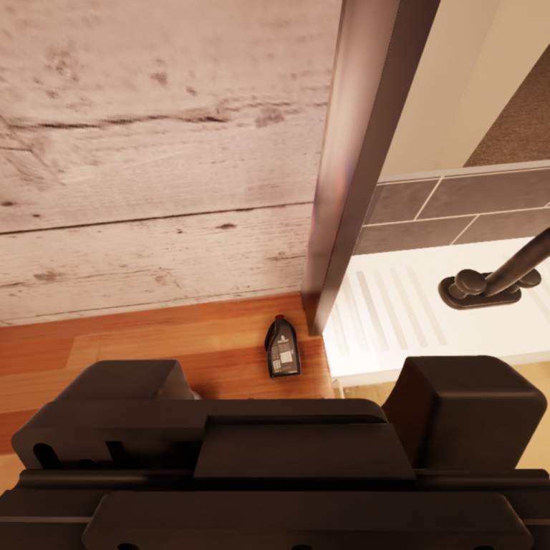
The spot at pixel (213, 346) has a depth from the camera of 222 mm.
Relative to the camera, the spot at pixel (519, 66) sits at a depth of 681 mm.
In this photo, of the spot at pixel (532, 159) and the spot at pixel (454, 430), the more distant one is the spot at pixel (532, 159).
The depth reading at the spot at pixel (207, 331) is 229 mm.
